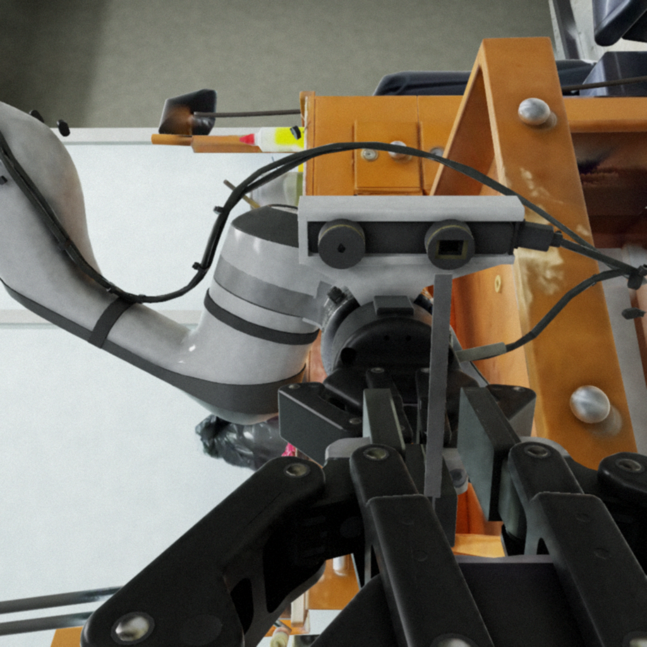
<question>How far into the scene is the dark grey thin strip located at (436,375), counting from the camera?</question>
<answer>7.3 inches.</answer>
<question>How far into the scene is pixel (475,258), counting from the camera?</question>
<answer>13.4 inches.</answer>
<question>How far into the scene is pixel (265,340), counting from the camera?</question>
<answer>16.9 inches.</answer>
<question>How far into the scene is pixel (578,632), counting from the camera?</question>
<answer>3.4 inches.</answer>
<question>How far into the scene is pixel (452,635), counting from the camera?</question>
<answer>3.0 inches.</answer>
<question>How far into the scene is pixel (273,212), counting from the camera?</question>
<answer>16.7 inches.</answer>
